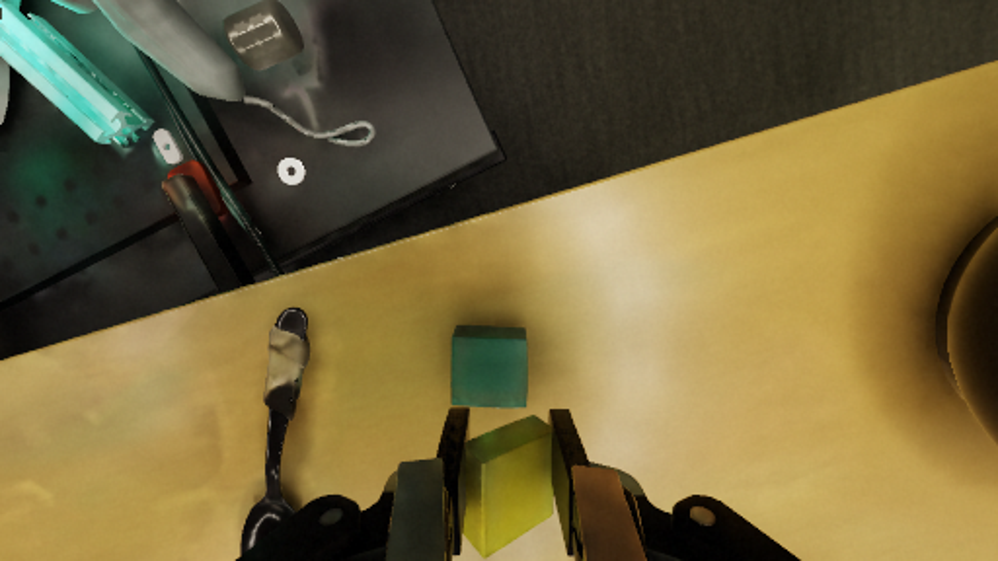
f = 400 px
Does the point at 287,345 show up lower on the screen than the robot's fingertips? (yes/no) No.
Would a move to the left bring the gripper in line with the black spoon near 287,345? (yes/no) Yes
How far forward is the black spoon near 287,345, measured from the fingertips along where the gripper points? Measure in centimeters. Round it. Around 7 cm forward.
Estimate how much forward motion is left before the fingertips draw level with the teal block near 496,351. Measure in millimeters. Something like 45 mm.
